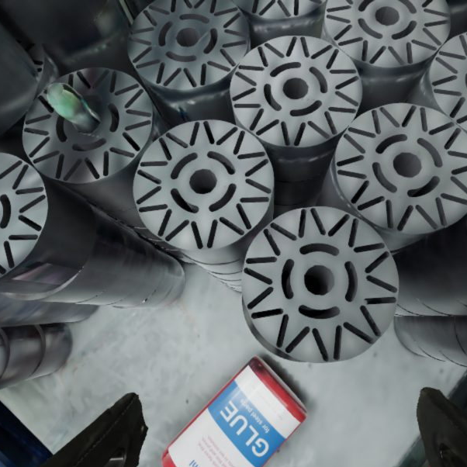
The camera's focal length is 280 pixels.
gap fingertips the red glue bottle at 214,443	26cm
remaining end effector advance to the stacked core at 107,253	12cm
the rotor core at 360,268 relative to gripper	4cm to the right, 2cm up, 5cm forward
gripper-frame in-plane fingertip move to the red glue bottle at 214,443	6cm to the left, 23cm down
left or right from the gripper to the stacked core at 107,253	left
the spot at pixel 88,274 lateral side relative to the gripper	left
